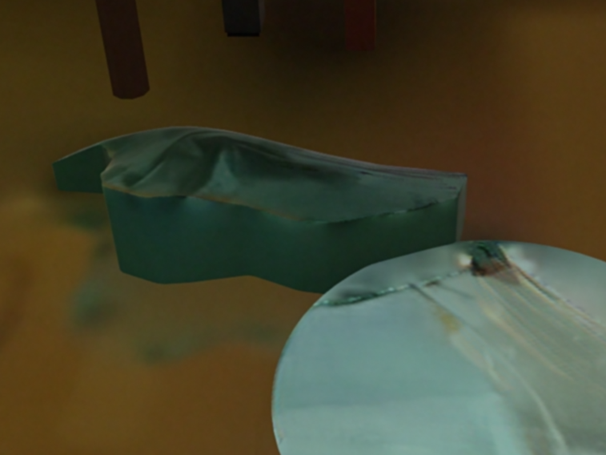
Query: am i right that the dark green block located at (158, 221) is further from camera than pixel (384, 440)
(Y/N)
Result: Y
Query: What is the distance between the camera and pixel (466, 255)?
Result: about 97 centimeters
Query: Quick one: depth of pixel (100, 145)?
Result: about 109 centimeters
Query: Looking at this photo, what's the depth of pixel (310, 370)?
Result: about 86 centimeters
